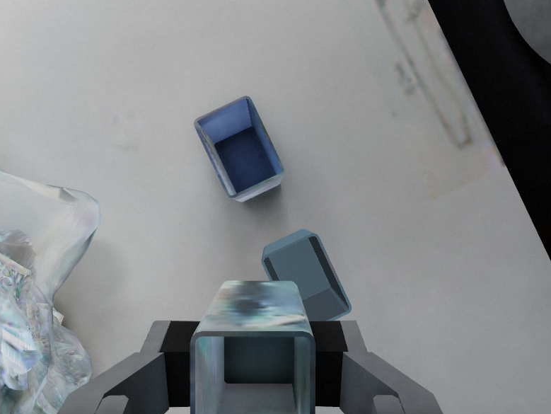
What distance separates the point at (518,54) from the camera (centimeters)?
around 28.4 cm
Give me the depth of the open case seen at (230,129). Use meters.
around 0.260 m
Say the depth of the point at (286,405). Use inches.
around 6.1 in
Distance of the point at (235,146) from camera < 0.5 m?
yes
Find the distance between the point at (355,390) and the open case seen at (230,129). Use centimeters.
around 18.0 cm
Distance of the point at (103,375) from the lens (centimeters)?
around 10.3 cm
